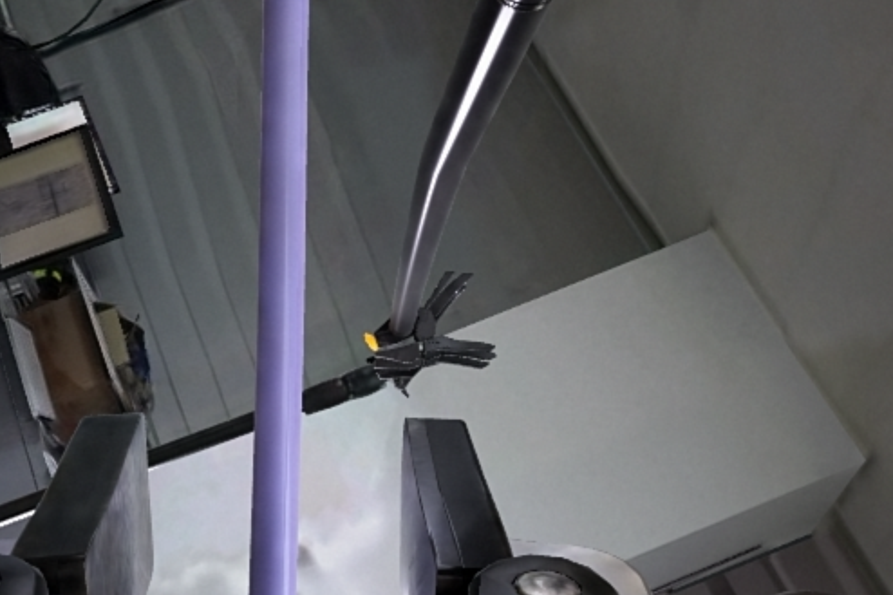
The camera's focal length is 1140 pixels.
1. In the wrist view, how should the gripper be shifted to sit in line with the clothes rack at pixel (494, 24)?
6.3 centimetres right / 4.0 centimetres up
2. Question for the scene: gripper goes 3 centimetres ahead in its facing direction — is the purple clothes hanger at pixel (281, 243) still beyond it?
yep
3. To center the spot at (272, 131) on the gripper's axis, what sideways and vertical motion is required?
0.2 centimetres left / 3.3 centimetres up
